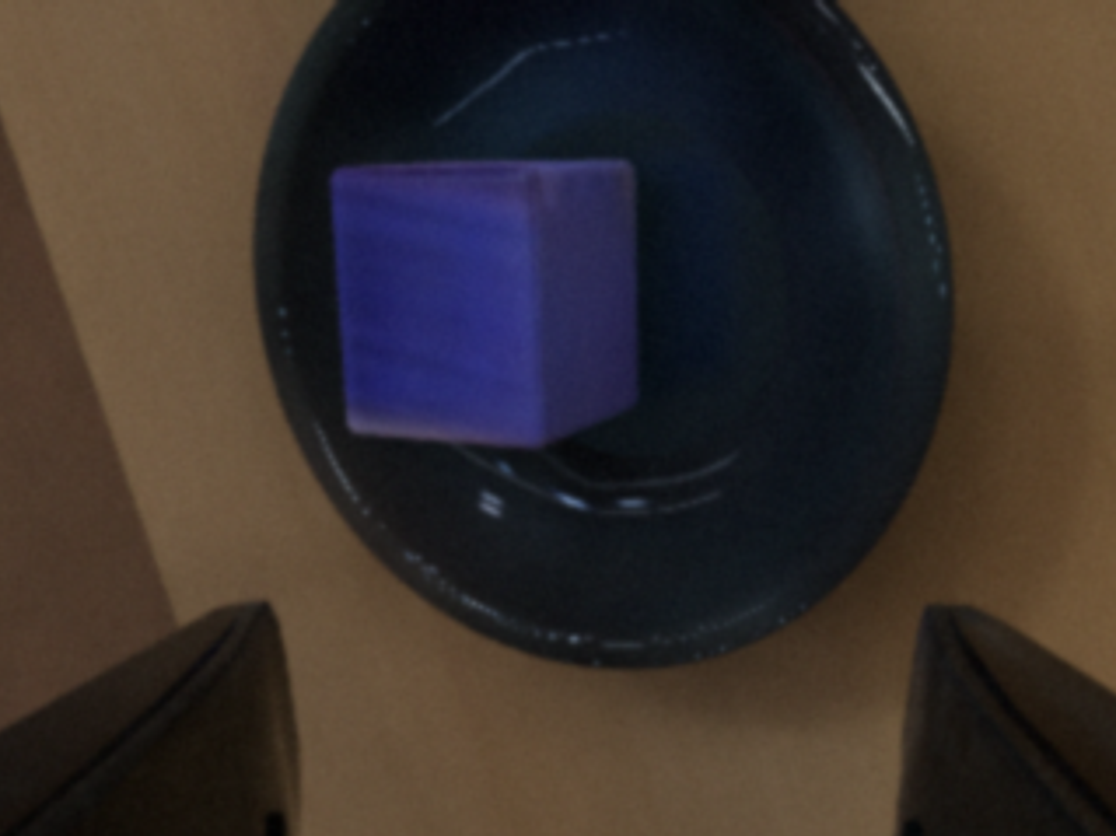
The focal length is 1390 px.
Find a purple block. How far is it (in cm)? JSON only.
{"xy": [547, 274], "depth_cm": 15.6}
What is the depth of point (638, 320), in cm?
18.1
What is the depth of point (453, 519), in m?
0.189
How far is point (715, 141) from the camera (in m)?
0.170
